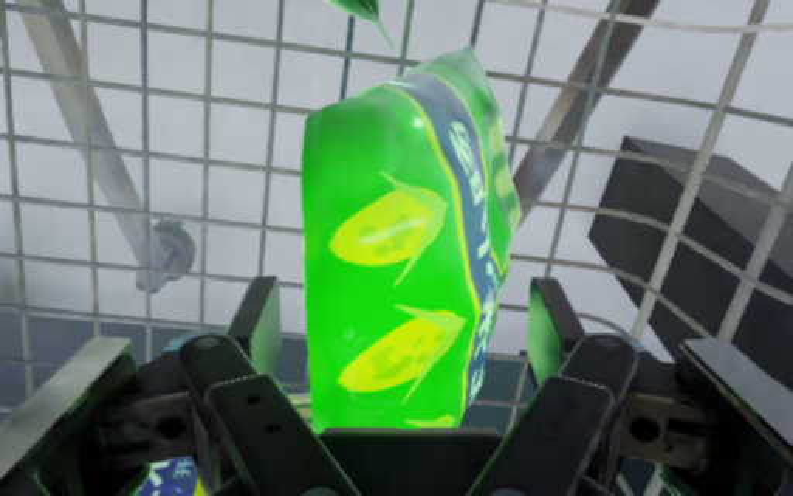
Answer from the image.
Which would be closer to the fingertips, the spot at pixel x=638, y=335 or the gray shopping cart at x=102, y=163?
the spot at pixel x=638, y=335
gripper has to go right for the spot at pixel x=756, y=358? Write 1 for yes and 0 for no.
1
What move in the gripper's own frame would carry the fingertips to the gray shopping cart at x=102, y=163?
18.9 centimetres left, then 2.7 centimetres down, then 26.6 centimetres forward
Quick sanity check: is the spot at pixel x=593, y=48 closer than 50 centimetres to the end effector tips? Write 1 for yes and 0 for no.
1
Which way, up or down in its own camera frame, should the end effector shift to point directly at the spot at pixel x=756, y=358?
down
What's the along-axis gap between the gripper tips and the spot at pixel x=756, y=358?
21.3 centimetres
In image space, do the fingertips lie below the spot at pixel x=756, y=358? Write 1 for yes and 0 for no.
0
